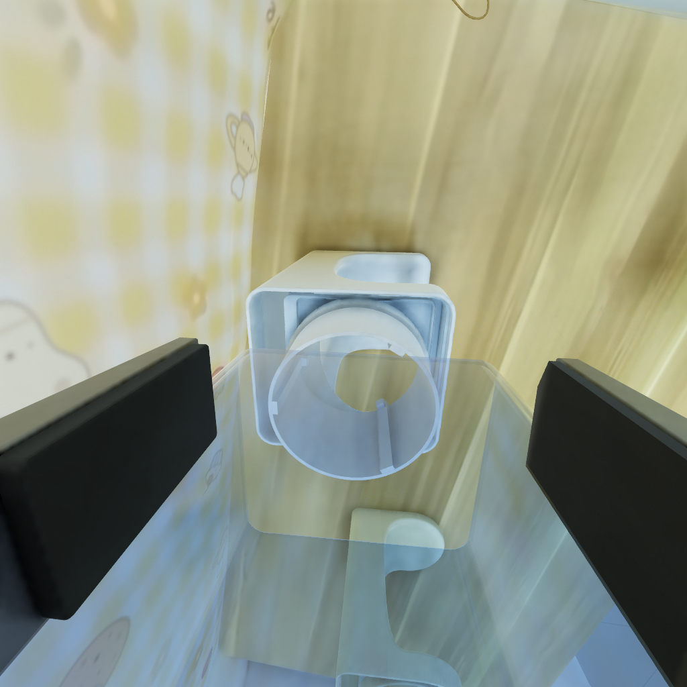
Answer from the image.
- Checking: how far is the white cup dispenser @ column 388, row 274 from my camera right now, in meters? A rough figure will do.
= 0.36
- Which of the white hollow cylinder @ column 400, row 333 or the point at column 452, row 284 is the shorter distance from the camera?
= white hollow cylinder @ column 400, row 333
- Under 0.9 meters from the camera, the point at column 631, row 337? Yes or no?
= Yes
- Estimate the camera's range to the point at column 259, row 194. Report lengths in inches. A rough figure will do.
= 14
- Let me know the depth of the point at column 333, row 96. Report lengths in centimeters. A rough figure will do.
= 31
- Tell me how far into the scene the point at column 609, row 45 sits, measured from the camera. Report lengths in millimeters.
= 284
